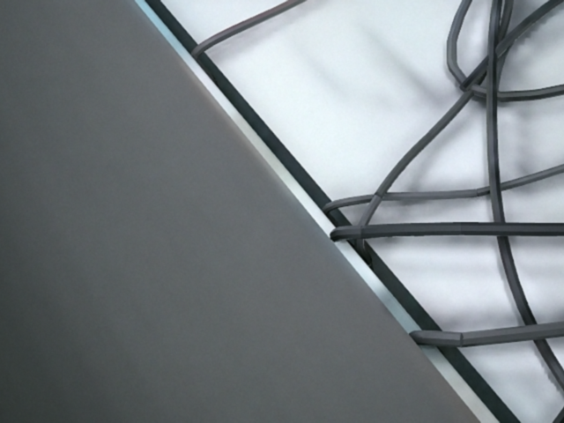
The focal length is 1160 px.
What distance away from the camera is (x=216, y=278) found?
0.47 meters

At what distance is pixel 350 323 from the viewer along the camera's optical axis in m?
0.45

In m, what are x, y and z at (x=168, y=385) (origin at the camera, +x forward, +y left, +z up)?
(0.448, 0.044, -0.067)

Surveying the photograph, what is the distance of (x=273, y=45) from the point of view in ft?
1.78

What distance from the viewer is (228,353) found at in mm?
451

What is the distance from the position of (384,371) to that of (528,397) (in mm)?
54

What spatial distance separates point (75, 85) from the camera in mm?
538

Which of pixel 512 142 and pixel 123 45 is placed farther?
pixel 123 45

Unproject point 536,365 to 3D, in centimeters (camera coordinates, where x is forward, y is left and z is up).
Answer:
(43.7, -9.6, -5.8)

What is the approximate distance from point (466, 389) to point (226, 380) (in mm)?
91

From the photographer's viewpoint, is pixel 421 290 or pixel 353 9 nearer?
pixel 421 290

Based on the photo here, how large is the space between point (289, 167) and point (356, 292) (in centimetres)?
9.5

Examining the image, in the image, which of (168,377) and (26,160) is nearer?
(168,377)

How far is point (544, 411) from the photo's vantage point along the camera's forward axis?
16.80 inches

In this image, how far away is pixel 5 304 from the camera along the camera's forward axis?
18.87 inches

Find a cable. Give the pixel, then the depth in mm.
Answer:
(496, 335), 427 mm

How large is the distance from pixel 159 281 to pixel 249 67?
0.396 ft

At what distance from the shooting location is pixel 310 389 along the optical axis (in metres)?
0.44
